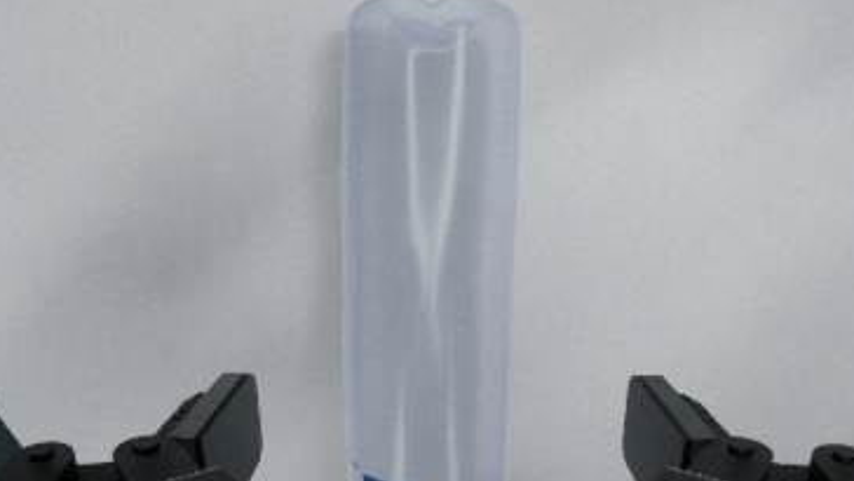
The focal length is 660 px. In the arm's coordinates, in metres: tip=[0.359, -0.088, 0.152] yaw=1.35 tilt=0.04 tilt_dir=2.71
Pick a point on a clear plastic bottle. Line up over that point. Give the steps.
Clear plastic bottle: pixel (458, 118)
Where the gripper would land: (440, 341)
Offset right in the picture ~ 0.005 m
Offset up in the picture ~ 0.070 m
Picture right, in the arm's axes = (cos(yaw), sin(yaw)) = (cos(1.35), sin(1.35)) = (0.219, 0.976)
Picture up, in the arm's axes = (-sin(yaw), cos(yaw)) = (-0.976, 0.219)
Move = offset right * picture right + offset up * picture up = 0.005 * (0.219, 0.976) + 0.070 * (-0.976, 0.219) = (-0.067, 0.020) m
New position = tip + move = (0.359, -0.088) + (-0.067, 0.020) = (0.292, -0.068) m
Distance to move = sqrt((-0.067)**2 + 0.020**2) = 0.070 m
Already lined up (within 0.02 m)? 0.070 >= 0.02, so no
